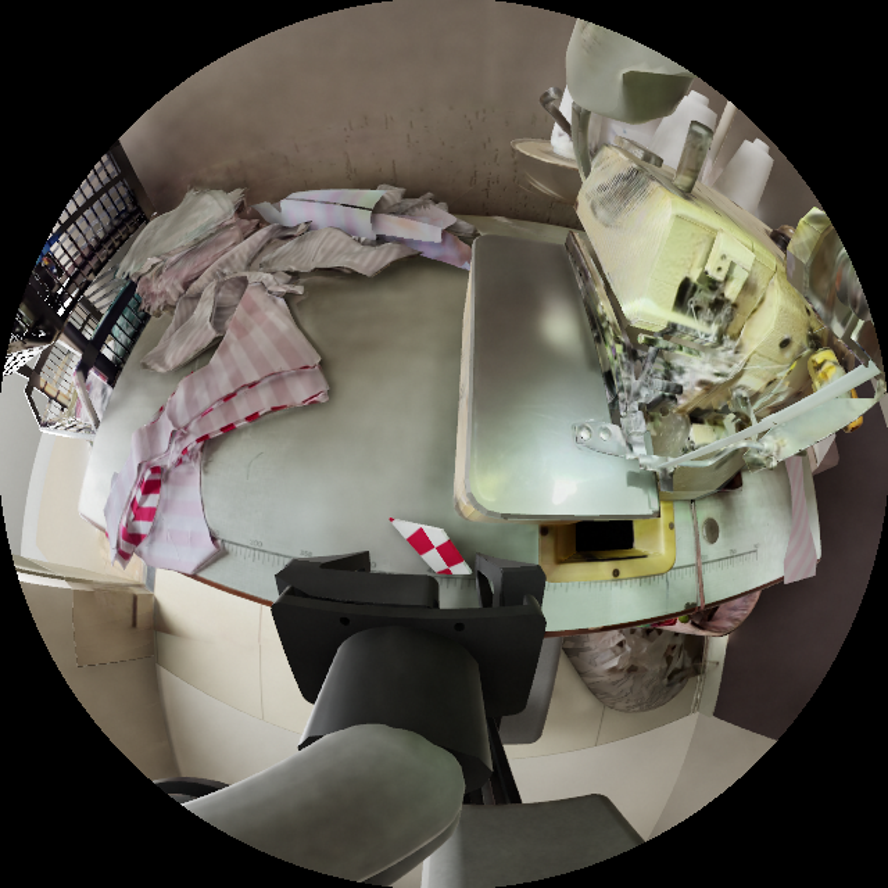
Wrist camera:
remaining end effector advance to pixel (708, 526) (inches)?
0.5

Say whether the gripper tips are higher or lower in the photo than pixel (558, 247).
lower

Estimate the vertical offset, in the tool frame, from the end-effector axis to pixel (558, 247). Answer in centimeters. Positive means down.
-23.9

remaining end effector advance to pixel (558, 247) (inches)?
1.5

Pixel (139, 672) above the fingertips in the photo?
no

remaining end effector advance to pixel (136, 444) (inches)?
1.2

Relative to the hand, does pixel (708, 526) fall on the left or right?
right

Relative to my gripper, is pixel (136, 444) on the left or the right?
left

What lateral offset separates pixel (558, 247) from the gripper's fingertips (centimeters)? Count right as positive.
11.0

